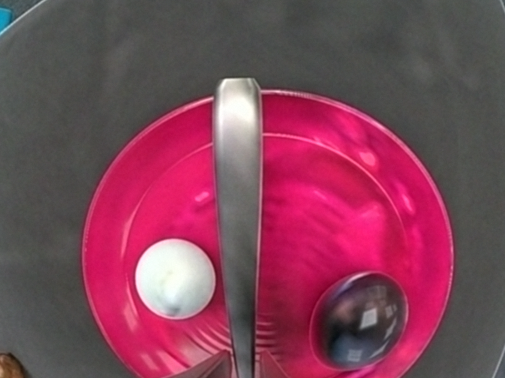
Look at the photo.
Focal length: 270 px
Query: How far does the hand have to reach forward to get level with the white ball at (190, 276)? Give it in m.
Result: around 0.018 m
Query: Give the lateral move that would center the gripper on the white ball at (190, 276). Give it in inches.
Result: left by 0.8 in
